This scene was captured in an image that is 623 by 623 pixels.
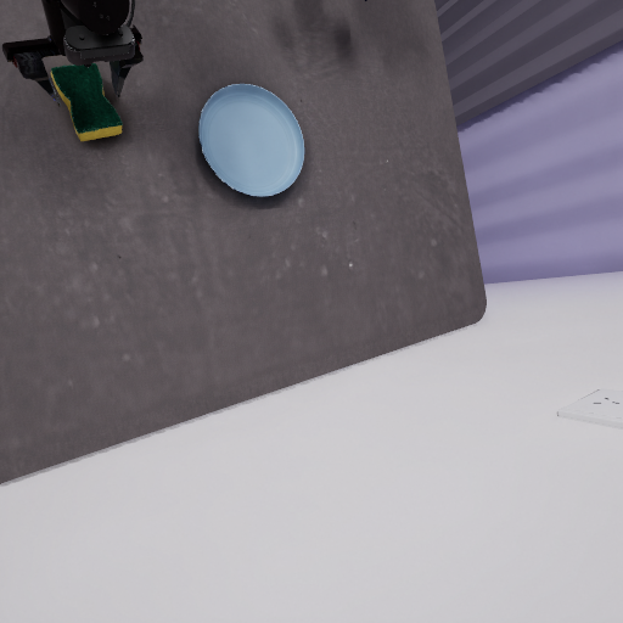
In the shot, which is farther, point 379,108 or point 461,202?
point 461,202

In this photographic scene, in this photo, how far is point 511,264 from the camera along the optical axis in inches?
71.37

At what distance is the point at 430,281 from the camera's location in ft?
3.28

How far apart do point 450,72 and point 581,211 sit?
820 millimetres

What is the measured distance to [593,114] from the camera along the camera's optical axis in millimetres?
1456

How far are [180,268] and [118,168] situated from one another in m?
0.18

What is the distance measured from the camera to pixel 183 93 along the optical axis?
74.9cm

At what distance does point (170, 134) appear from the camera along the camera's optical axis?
738 millimetres

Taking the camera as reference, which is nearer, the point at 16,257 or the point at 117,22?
the point at 117,22

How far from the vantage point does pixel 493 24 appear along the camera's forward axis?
1.67 meters

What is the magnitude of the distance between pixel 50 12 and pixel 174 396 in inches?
21.40

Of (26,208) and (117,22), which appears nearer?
(117,22)

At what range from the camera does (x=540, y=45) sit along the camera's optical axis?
1532 mm

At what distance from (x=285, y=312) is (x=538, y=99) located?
139.2 centimetres

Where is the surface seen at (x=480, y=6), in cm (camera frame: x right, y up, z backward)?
(64.9, 117.3, -170.2)

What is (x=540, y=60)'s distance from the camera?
154.4 cm

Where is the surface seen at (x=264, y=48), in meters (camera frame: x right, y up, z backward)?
(-0.087, 0.489, -0.821)
